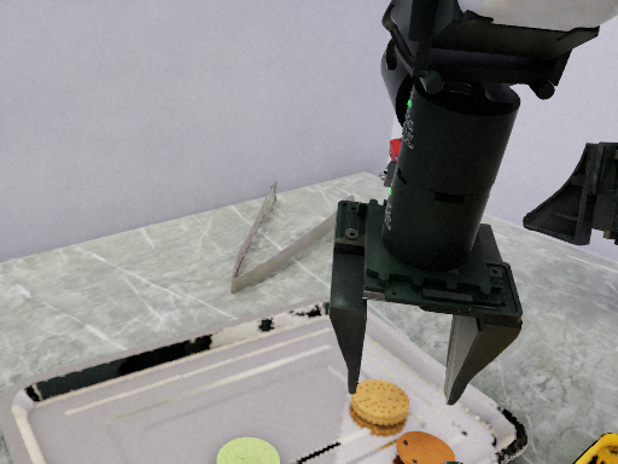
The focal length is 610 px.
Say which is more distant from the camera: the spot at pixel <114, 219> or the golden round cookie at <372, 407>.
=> The spot at pixel <114, 219>
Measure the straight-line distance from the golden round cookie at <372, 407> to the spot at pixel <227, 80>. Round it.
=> 50 centimeters
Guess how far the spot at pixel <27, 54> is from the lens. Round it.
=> 62 centimeters
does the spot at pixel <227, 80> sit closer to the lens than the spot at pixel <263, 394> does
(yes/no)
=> No
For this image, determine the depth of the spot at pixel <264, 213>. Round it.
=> 85 centimeters
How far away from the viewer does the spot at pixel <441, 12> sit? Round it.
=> 27 centimeters
